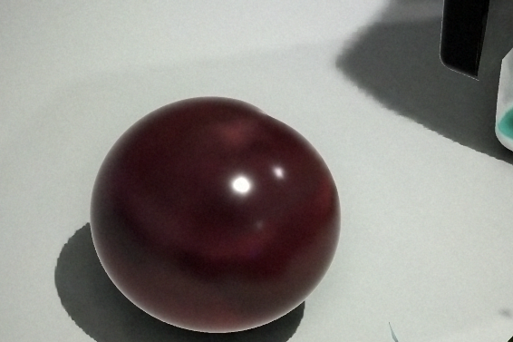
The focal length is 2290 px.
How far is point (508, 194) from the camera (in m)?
0.552
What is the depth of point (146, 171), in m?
0.478
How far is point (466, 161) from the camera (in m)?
0.560
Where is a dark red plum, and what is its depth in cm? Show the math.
Location: (249, 202)
Edges: (107, 153), (321, 280)
Span in the image = sqrt((321 - 107)^2 + (280 - 153)^2) = 249 px
Physical span: about 5.3 cm
Distance = focal length * physical span / span in the image = 2290 * 5.3 / 249 = 48.7 cm
